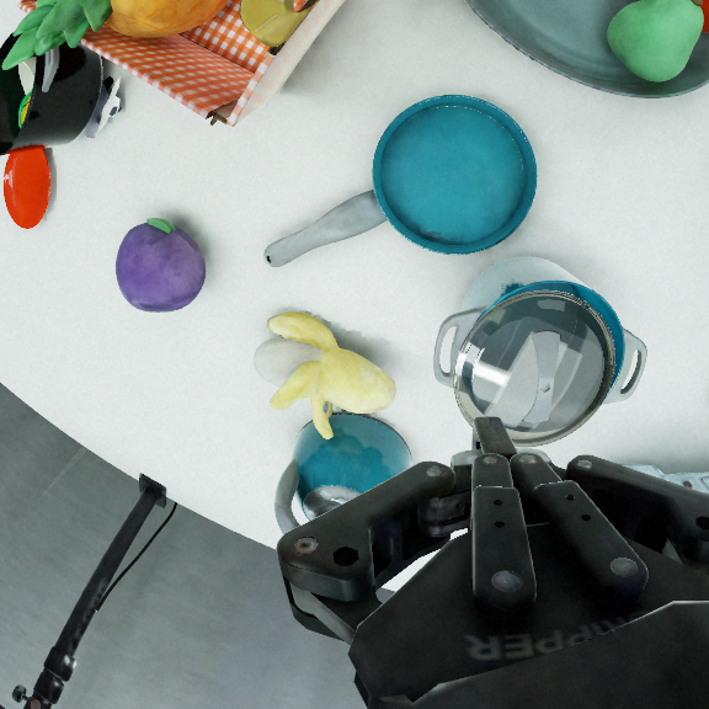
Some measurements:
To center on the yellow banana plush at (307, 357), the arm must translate left.
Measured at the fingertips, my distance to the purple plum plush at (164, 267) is 26 centimetres.
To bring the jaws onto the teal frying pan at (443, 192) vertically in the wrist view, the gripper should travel 12 centimetres up.
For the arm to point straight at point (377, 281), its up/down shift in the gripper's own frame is 6 centimetres up.
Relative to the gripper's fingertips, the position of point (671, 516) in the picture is lower.
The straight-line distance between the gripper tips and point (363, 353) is 19 centimetres.
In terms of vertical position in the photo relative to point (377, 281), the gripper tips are further down.
